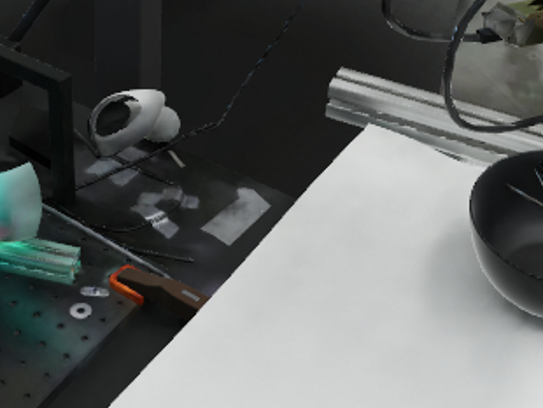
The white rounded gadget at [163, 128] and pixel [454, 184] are 32.0 cm apart.
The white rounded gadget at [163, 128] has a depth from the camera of 115.8 cm.
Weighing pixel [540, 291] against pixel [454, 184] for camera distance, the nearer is pixel [540, 291].
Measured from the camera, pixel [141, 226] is 106.8 cm away.
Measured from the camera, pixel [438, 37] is 72.1 cm away.
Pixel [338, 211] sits 95.7 cm from the camera.
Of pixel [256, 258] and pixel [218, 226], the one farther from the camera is pixel [218, 226].
